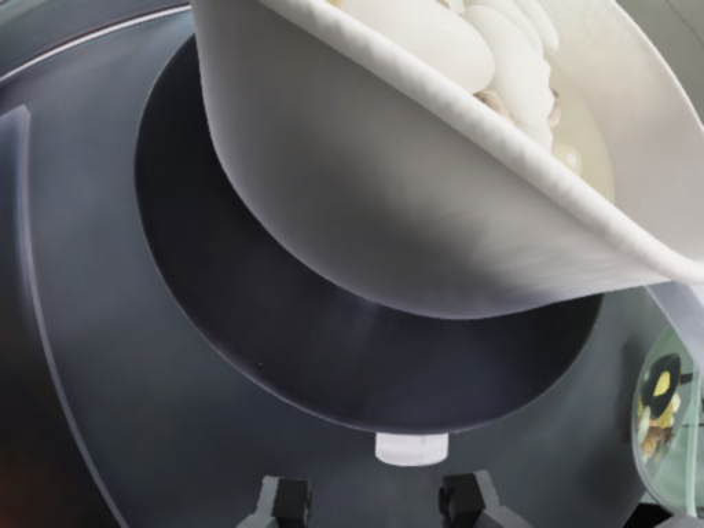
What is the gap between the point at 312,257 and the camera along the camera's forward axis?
87 mm

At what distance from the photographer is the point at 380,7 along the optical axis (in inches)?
2.74

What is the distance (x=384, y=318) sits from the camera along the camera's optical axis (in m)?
0.114

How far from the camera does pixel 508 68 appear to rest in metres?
0.077

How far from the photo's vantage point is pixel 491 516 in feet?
0.247

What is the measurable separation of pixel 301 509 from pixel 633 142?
19.2 centimetres

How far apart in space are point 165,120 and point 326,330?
3.98 inches

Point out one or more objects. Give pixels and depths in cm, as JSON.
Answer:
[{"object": "white dumpling", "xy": [516, 61], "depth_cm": 7.5}]

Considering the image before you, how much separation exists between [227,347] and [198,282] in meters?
0.022

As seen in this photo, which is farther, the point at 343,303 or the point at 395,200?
the point at 343,303

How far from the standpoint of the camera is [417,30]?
0.230 ft

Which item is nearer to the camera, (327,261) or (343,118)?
(343,118)

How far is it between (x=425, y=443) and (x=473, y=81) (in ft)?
0.416

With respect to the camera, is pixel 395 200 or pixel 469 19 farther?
pixel 469 19

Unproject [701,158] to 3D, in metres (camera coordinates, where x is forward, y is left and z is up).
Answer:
(0.075, -0.128, 0.039)

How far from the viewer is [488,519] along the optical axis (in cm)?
7.6

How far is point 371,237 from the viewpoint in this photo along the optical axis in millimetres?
61

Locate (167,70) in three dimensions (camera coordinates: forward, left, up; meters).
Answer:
(0.120, 0.082, 0.085)
